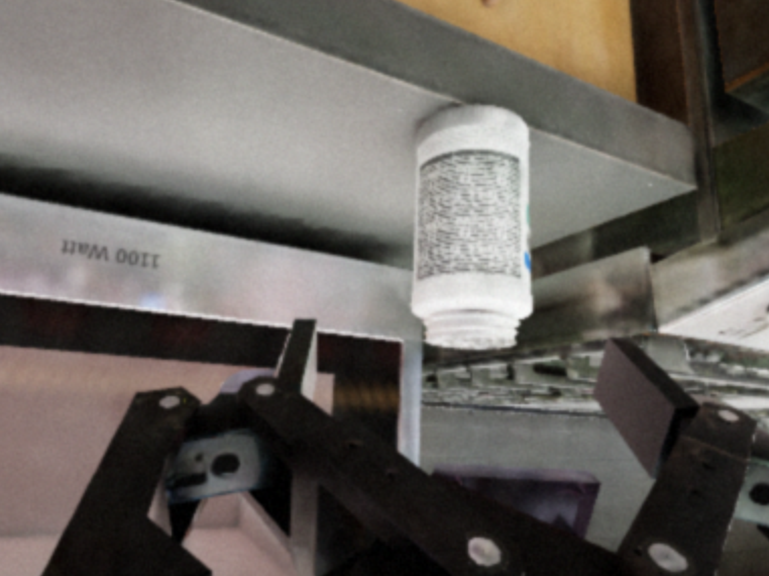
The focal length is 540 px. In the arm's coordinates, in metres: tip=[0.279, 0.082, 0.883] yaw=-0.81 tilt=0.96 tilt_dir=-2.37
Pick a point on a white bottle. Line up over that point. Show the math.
White bottle: pixel (465, 203)
Going straight down, the gripper lands: above the picture
Offset right in the picture ≈ 0.012 m
Offset up in the picture ≈ -0.038 m
Picture right, in the arm's axes = (cos(yaw), sin(yaw)) = (cos(-0.81), sin(-0.81)) = (0.689, -0.724)
Picture up, in the arm's axes = (-sin(yaw), cos(yaw)) = (0.724, 0.689)
Move = offset right * picture right + offset up * picture up = 0.012 * (0.689, -0.724) + (-0.038) * (0.724, 0.689) = (-0.019, -0.035) m
Target = tip + move = (0.279, 0.082) + (-0.019, -0.035) = (0.260, 0.047) m
Distance to move = sqrt((-0.019)^2 + (-0.035)^2) = 0.040 m
Lined up before the move (within 0.02 m)? 0.040 >= 0.02, so no
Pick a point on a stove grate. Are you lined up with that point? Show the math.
Stove grate: pixel (521, 380)
Going straight down, the gripper lands: above the picture
Offset right in the picture ≈ 0.110 m
Offset up in the picture ≈ -0.270 m
Picture right, in the arm's axes = (cos(yaw), sin(yaw)) = (cos(-0.81), sin(-0.81)) = (0.689, -0.724)
Picture up, in the arm's axes = (-sin(yaw), cos(yaw)) = (0.724, 0.689)
Move = offset right * picture right + offset up * picture up = 0.110 * (0.689, -0.724) + (-0.270) * (0.724, 0.689) = (-0.120, -0.266) m
Target = tip + move = (0.279, 0.082) + (-0.120, -0.266) = (0.159, -0.184) m
Distance to move = sqrt((-0.120)^2 + (-0.266)^2) = 0.292 m
Lined up (within 0.02 m)? 0.292 >= 0.02, so no
